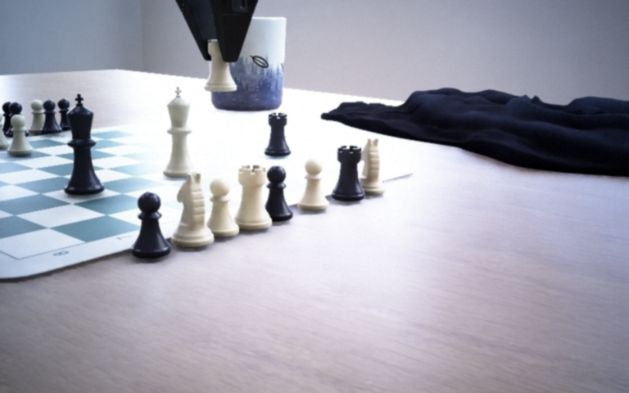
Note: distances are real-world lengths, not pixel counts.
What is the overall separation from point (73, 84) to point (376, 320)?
3.409ft

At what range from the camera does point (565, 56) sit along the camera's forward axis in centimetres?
213.7

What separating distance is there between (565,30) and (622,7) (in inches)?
6.54

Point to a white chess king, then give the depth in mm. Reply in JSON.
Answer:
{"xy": [177, 112], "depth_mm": 537}

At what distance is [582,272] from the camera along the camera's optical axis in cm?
37.1

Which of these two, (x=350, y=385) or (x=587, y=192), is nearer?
(x=350, y=385)

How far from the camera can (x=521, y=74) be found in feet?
7.343

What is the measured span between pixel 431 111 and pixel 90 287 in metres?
0.542

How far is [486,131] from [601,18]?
155.4 cm

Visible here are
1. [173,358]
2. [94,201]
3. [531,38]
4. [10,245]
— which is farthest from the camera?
[531,38]

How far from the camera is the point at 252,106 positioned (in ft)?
3.016

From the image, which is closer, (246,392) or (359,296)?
(246,392)

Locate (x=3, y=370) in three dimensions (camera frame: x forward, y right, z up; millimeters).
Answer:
(260, -109, -61)

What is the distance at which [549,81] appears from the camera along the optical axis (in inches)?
85.92

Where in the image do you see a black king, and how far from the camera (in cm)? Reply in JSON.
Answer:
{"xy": [87, 182], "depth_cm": 48.9}

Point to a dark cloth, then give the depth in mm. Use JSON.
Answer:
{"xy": [574, 130], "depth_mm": 650}

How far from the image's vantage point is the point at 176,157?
546mm

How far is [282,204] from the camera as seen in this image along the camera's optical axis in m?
0.446

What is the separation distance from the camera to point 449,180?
57.0 cm

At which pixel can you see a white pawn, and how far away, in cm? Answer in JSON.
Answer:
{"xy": [25, 149], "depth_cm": 61.8}

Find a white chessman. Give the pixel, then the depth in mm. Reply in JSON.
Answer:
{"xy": [214, 83], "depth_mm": 515}

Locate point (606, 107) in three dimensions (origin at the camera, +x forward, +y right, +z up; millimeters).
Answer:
(758, 298, 91)
